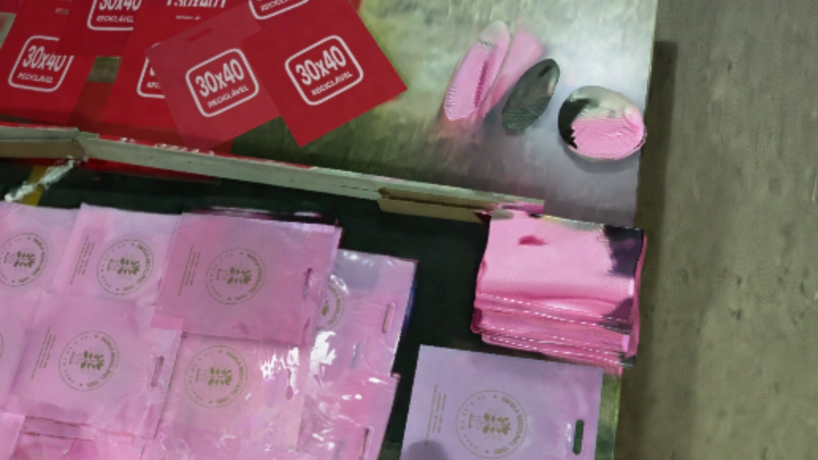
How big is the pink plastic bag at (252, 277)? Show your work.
True size ~ 40.7 cm
Edge pixels: (166, 268), (321, 285)
Apparent size = sqrt((321 - 166)**2 + (285 - 268)**2) = 156 px
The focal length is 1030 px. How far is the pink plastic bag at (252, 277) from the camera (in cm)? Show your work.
Depth = focal length * true size / apparent size = 1030 * 40.7 / 156 = 268.7 cm
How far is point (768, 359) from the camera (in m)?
3.003
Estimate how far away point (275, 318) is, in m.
2.488
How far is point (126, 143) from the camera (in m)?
2.693
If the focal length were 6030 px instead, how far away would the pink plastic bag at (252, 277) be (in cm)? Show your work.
Depth = focal length * true size / apparent size = 6030 * 40.7 / 156 = 1573.2 cm
